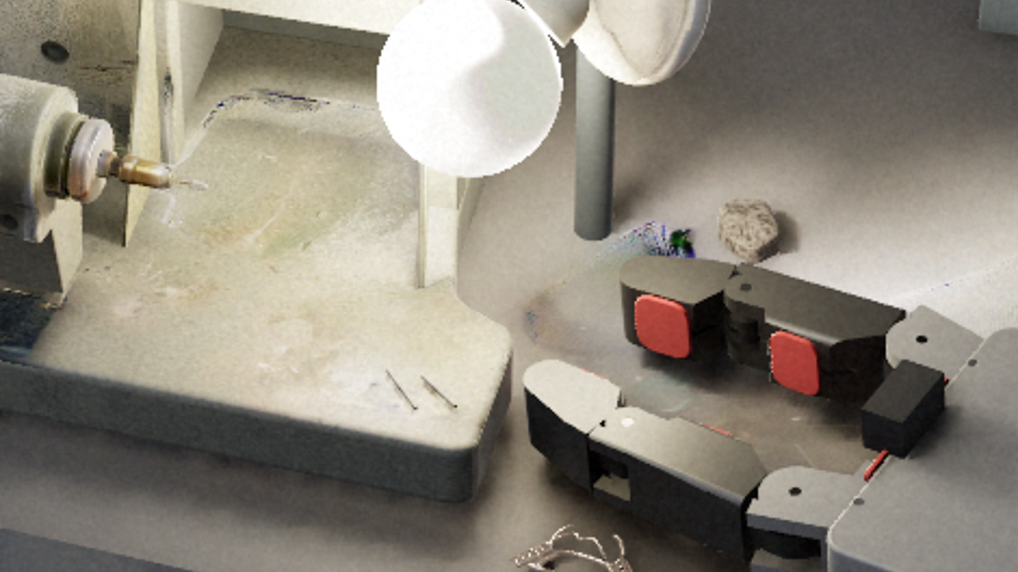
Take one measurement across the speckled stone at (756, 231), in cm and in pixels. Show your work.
Actual size: about 3.2 cm
Edge pixels: (717, 231), (779, 231)
Size in pixels = 779 - 717 = 62 px
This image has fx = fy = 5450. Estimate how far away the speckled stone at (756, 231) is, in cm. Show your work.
Distance = focal length * actual size / size in pixels = 5450 * 3.2 / 62 = 281.3 cm
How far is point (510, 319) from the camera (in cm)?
271.4
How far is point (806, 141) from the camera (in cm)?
281.3
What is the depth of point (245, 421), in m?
2.611
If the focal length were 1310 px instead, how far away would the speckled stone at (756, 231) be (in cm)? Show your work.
Distance = focal length * actual size / size in pixels = 1310 * 3.2 / 62 = 67.6 cm
